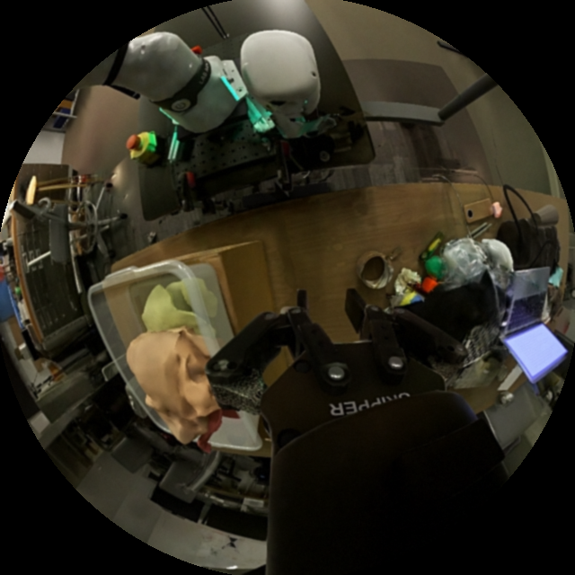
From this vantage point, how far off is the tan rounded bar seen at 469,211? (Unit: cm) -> 40.4 cm
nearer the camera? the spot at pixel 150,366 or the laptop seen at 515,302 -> the spot at pixel 150,366
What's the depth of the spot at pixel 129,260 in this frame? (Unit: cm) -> 60.0 cm
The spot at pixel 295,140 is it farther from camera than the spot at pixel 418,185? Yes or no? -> no
